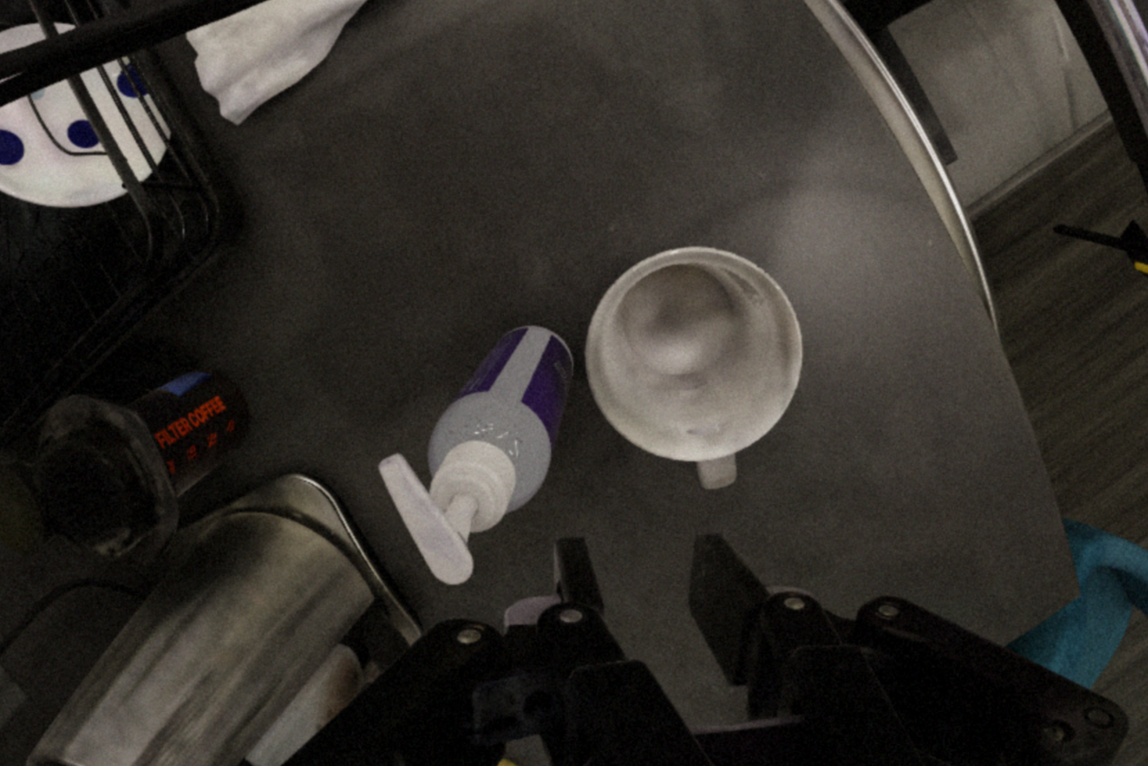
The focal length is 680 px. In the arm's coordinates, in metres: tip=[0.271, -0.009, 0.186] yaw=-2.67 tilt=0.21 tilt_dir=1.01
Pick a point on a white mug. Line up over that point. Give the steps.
White mug: at (652, 369)
Spot straight below the gripper: (629, 360)
Offset right in the image ≈ 0.013 m
Offset up in the image ≈ -0.007 m
Image right, in the arm's axes = (cos(yaw), sin(yaw)) = (cos(-2.67), sin(-2.67)) = (-0.891, -0.454)
Image up, in the arm's axes = (-sin(yaw), cos(yaw)) = (0.454, -0.891)
Move = offset right × image right + offset up × image up = 0.013 × (-0.891, -0.454) + (-0.007) × (0.454, -0.891) = (-0.015, 0.000) m
New position = tip + move = (0.271, -0.009) + (-0.015, 0.000) = (0.256, -0.009) m
Distance to move = √((-0.015)² + 0.000²) = 0.015 m
Lined up before moving (within 0.02 m)? 0.015 < 0.02, so yes
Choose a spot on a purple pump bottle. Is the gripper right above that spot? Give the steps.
Purple pump bottle: at (513, 417)
Spot straight below the gripper: (629, 360)
Offset right in the image ≈ -0.044 m
Offset up in the image ≈ 0.009 m, ignoring height (the point only appears below the landing spot because of the viewpoint)
Image right, in the arm's axes = (cos(yaw), sin(yaw)) = (cos(-2.67), sin(-2.67)) = (-0.891, -0.454)
Image up, in the arm's axes = (-sin(yaw), cos(yaw)) = (0.454, -0.891)
Move = offset right × image right + offset up × image up = -0.044 × (-0.891, -0.454) + 0.009 × (0.454, -0.891) = (0.043, 0.012) m
New position = tip + move = (0.271, -0.009) + (0.043, 0.012) = (0.314, 0.003) m
Distance to move = √(0.043² + 0.012²) = 0.045 m
Lined up (within 0.02 m)? 0.045 ≥ 0.02, so no
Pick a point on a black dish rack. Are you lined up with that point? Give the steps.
Black dish rack: at (68, 320)
Spot straight below the gripper: (629, 360)
Offset right in the image ≈ -0.380 m
Offset up in the image ≈ 0.027 m
Image right, in the arm's axes = (cos(yaw), sin(yaw)) = (cos(-2.67), sin(-2.67)) = (-0.891, -0.454)
Image up, in the arm's axes = (-sin(yaw), cos(yaw)) = (0.454, -0.891)
Move = offset right × image right + offset up × image up = -0.380 × (-0.891, -0.454) + 0.027 × (0.454, -0.891) = (0.351, 0.148) m
New position = tip + move = (0.271, -0.009) + (0.351, 0.148) = (0.622, 0.139) m
Distance to move = √(0.351² + 0.148²) = 0.381 m
Lined up (within 0.02 m)? 0.381 ≥ 0.02, so no
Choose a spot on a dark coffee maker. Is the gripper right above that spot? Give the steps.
Dark coffee maker: at (177, 435)
Spot straight below the gripper: (629, 360)
Offset right in the image ≈ -0.244 m
Offset up in the image ≈ -0.032 m
Image right, in the arm's axes = (cos(yaw), sin(yaw)) = (cos(-2.67), sin(-2.67)) = (-0.891, -0.454)
Image up, in the arm's axes = (-sin(yaw), cos(yaw)) = (0.454, -0.891)
Move = offset right × image right + offset up × image up = -0.244 × (-0.891, -0.454) + (-0.032) × (0.454, -0.891) = (0.203, 0.139) m
New position = tip + move = (0.271, -0.009) + (0.203, 0.139) = (0.474, 0.130) m
Distance to move = √(0.203² + 0.139²) = 0.246 m
Lined up (within 0.02 m)? 0.246 ≥ 0.02, so no
